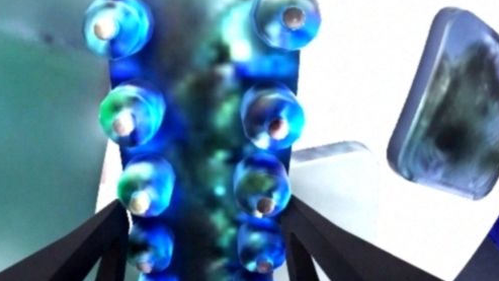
Query: Is the cover at pixel x=434, y=140 right of the gripper or left of it?
Result: Right
Query: Suppose you drive the end effector forward by 2 centimeters. Would you still come up short of the cover at pixel x=434, y=140? True or false?
Result: True
